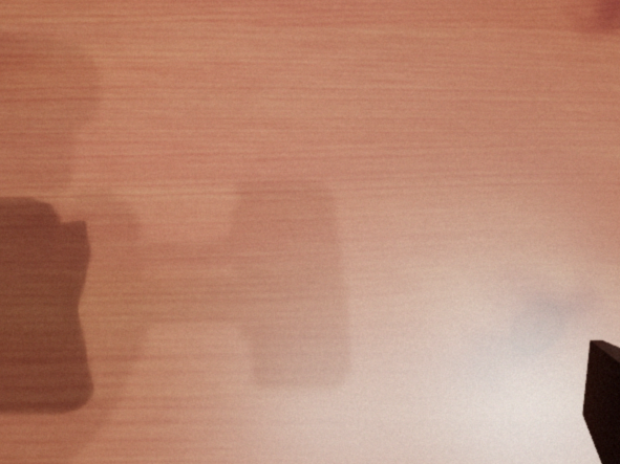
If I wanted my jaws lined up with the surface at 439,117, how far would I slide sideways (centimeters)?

Right: 6.8 centimeters

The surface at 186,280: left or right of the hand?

Left

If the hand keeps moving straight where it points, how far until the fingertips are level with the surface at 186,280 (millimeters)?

176 millimeters

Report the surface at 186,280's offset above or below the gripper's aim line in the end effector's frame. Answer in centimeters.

Down: 6.3 centimeters

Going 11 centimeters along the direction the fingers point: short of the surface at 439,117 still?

Yes

